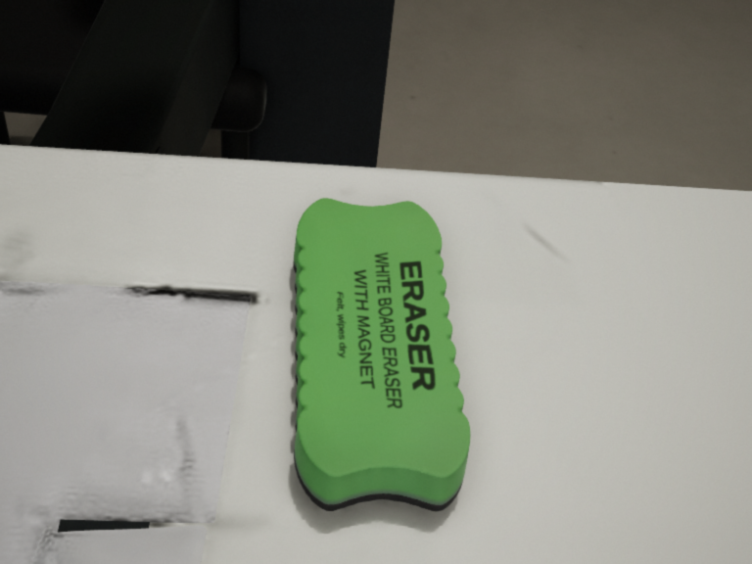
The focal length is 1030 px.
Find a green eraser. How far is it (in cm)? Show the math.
Location: (388, 434)
Edges: (294, 354), (456, 354)
Span in pixels = 456 - 294 = 162 px
Real span: about 5.3 cm
Depth = focal length * real span / span in pixels = 1030 * 5.3 / 162 = 33.7 cm
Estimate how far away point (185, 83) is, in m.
0.803
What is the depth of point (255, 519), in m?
0.309
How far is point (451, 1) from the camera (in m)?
1.981
